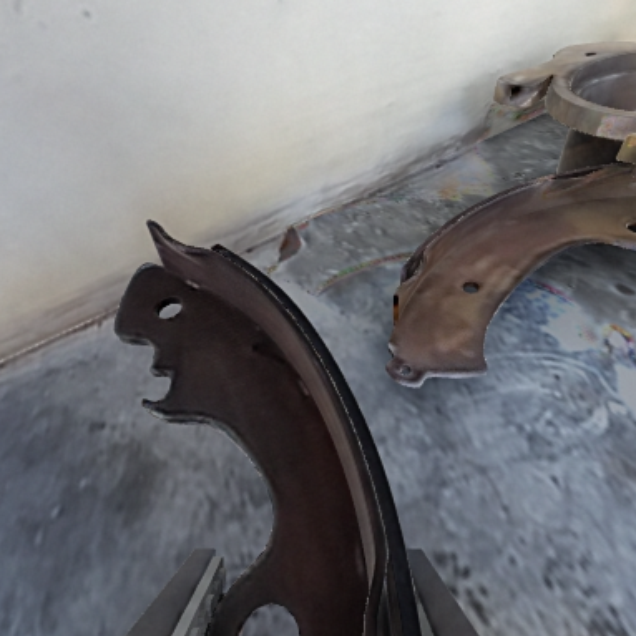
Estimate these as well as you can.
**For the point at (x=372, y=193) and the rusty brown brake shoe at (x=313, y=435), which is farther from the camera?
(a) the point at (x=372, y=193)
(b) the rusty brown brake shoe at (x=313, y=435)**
a

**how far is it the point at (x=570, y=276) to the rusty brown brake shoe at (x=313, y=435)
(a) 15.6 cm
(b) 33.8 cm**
a

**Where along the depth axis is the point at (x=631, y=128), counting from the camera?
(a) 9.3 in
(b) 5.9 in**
b

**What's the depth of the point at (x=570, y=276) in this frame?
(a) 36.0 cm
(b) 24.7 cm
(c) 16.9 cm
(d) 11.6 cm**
c

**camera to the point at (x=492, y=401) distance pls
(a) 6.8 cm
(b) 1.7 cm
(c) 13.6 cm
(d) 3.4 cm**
c

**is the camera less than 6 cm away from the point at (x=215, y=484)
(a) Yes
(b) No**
b

